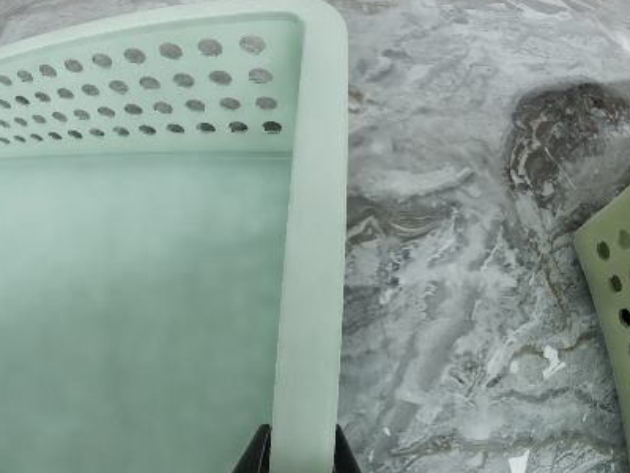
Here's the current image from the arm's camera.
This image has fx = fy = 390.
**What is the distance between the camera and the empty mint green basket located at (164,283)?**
16.1 cm.

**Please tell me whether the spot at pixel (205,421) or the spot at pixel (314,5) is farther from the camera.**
The spot at pixel (205,421).

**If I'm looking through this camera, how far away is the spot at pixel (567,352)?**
14.1 cm.

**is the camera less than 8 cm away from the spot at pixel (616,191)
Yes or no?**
No.

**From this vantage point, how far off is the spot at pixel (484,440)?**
13.4 cm.

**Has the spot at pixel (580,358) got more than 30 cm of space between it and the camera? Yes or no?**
No.

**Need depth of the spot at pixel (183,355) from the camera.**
15.1 cm.

